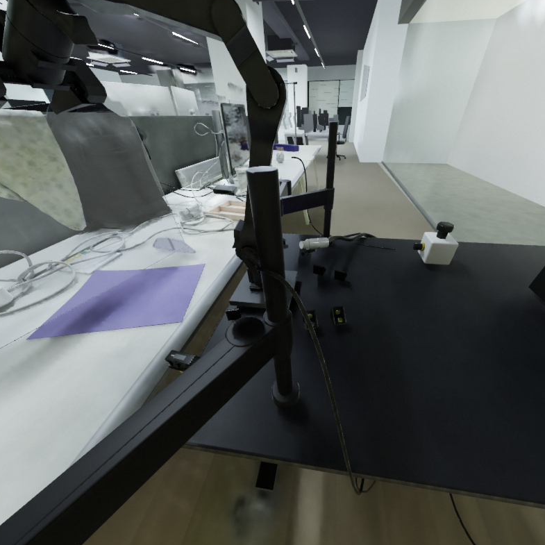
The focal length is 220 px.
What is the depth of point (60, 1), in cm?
27.1
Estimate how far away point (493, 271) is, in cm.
64.3
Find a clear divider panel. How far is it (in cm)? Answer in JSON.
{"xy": [30, 253], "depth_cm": 47.6}
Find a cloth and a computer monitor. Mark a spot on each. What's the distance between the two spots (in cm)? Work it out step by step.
Cloth: pixel (1, 144), depth ≈ 41.5 cm
Computer monitor: pixel (234, 124), depth ≈ 142.3 cm
Gap in the image plane ≈ 76.9 cm
Depth gap = 142.3 − 41.5 = 100.8 cm
Straight-line distance = √(gap in the image plane² + depth gap²) = √(76.9² + 100.8²) = 126.8 cm
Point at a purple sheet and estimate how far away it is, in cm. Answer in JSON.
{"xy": [164, 296], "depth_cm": 59.4}
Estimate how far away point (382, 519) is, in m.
0.751
